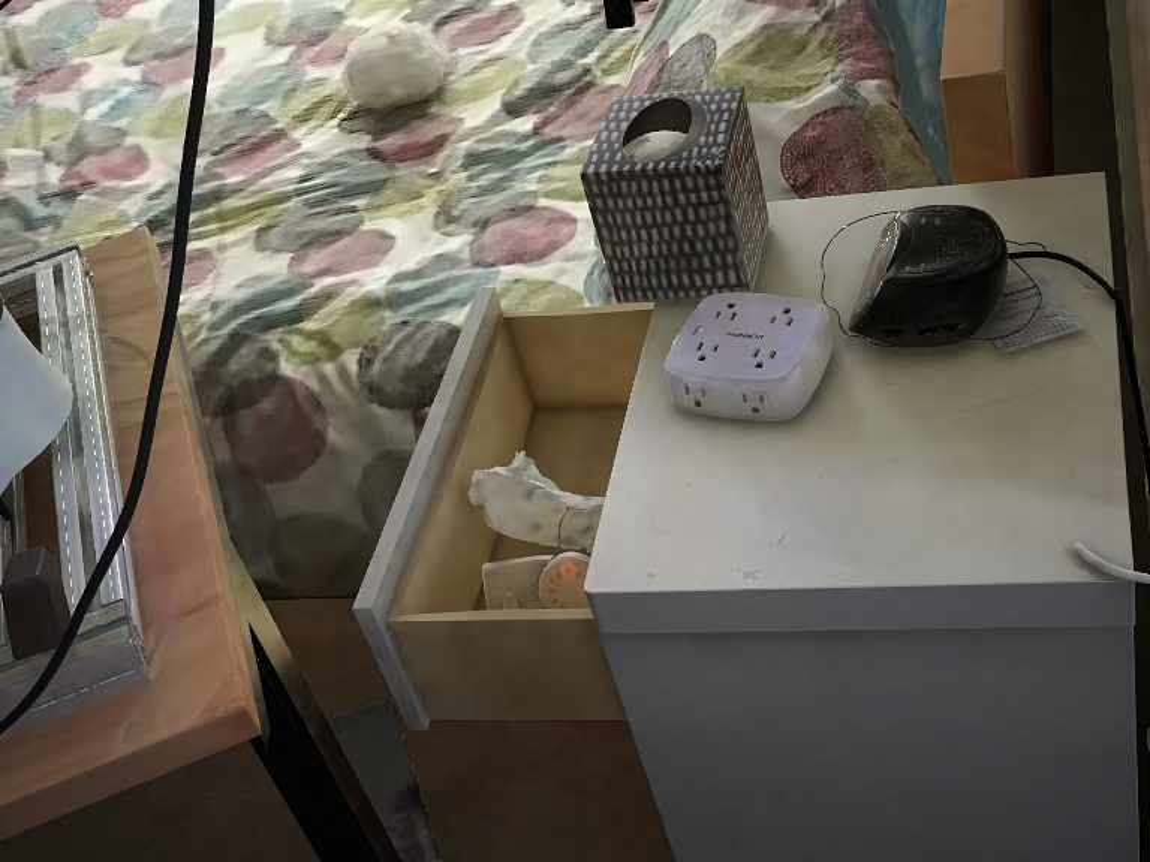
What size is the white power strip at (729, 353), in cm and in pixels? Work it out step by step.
Real span ≈ 11.5 cm
Opposite edges: (671, 347), (826, 364)
Span in pixels = sqrt((826 - 671)^2 + (364 - 347)^2) = 156 px
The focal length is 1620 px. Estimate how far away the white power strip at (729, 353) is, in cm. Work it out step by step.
Depth = focal length * real span / span in pixels = 1620 * 11.5 / 156 = 119.4 cm
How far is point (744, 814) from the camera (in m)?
1.251
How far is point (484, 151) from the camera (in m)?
2.129
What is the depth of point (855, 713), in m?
1.143
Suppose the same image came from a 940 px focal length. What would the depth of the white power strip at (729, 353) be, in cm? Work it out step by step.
Depth = focal length * real span / span in pixels = 940 * 11.5 / 156 = 69.3 cm
